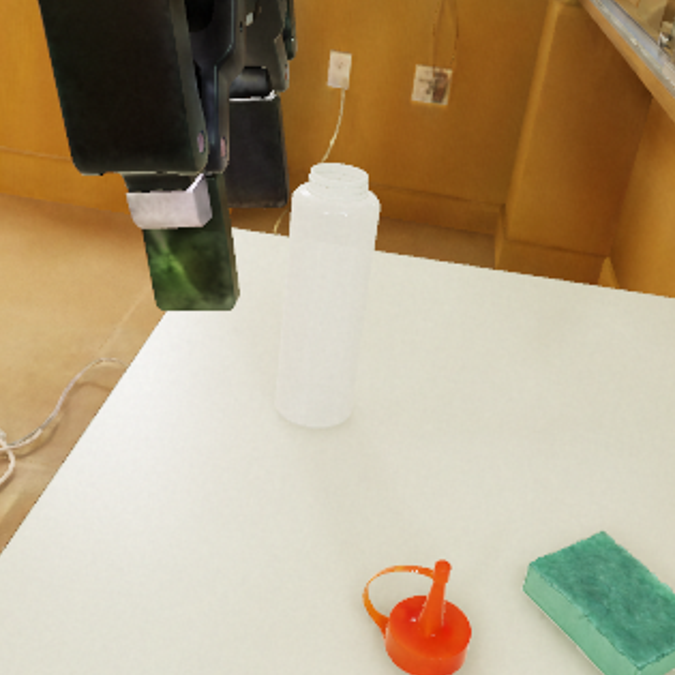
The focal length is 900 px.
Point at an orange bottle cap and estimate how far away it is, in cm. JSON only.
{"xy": [425, 639], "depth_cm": 42.9}
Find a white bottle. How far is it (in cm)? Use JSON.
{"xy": [331, 243], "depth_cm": 52.4}
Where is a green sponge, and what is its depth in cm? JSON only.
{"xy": [596, 601], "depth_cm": 46.0}
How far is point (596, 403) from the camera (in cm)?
67.5
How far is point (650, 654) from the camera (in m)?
0.434
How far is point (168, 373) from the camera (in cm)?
62.5
